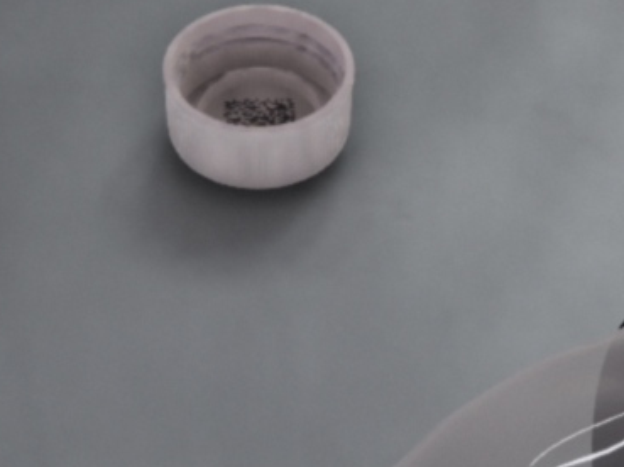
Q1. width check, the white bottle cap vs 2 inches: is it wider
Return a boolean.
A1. False

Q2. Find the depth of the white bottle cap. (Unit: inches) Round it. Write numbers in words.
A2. Thirteen inches.

